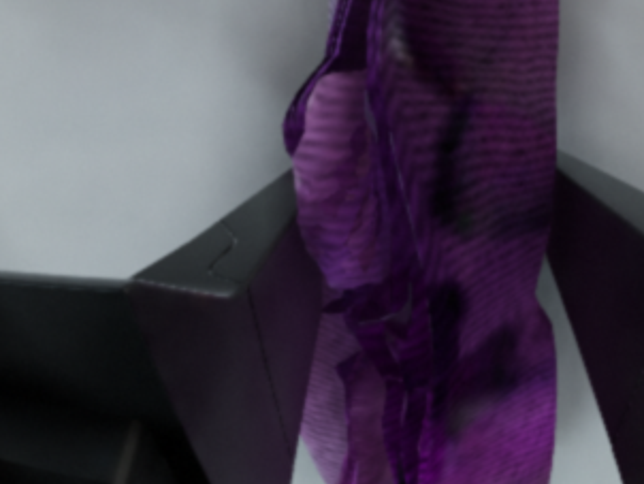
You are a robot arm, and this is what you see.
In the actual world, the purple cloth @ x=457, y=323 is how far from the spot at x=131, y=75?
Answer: I get 9.2 cm.
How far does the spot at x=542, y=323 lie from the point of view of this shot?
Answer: Estimated at 10.0 cm.
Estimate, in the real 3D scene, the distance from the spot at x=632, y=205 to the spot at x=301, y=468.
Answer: My estimate is 10.6 cm.
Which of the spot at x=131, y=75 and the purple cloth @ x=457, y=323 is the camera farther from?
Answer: the spot at x=131, y=75
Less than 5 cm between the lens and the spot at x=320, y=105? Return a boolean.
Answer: False
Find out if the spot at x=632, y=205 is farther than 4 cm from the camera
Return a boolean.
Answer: True
